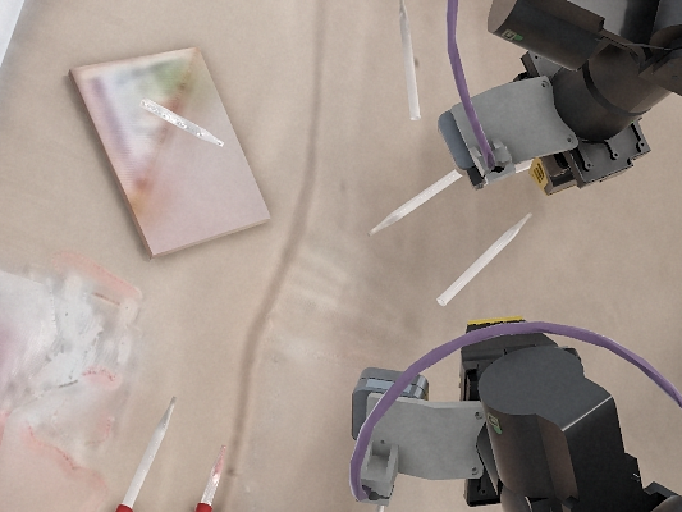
distance camera point (145, 36)
(in meters) Round it. Just the number.
=> 1.3
In the actual world, the tube at (408, 44) is how far from point (463, 373) in meters? Round it. Just the number.
=> 0.3
Distance of point (13, 186) from the lens in meters? Round it. Just the number.
=> 1.2
is the camera less than 2 m away from the pink rectangular block at (188, 169)
Yes or no?
=> yes
Say which is nearer to the lens: point (264, 216) or point (463, 373).
=> point (463, 373)
i need the depth for the tube at (408, 44)
(in meters) Round it. Just the number.
=> 1.3
